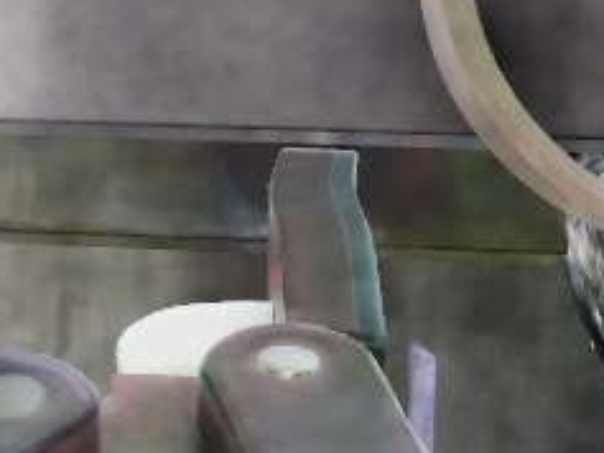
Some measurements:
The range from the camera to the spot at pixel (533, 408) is 1.106 m.
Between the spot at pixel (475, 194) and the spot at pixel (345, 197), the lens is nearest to the spot at pixel (345, 197).
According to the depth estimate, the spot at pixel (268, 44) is 0.273 m from the camera.
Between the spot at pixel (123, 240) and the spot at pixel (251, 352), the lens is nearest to the spot at pixel (251, 352).
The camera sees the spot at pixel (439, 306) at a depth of 1.113 m.
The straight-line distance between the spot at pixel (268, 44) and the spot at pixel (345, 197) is 0.120 m.
